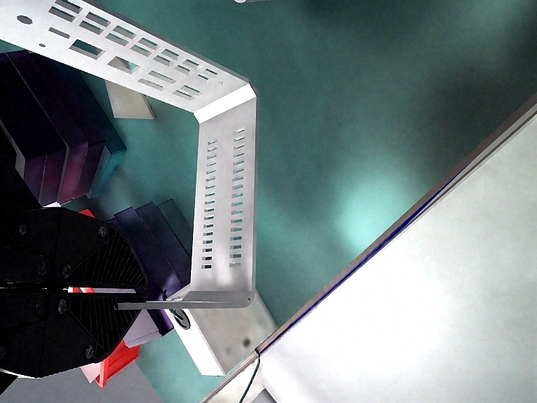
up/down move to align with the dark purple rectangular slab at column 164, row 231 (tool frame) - 0.07 m up
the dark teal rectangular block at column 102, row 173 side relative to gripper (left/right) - Left
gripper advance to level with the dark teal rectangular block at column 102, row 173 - 0.28 m
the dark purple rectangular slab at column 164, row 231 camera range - 0.45 m
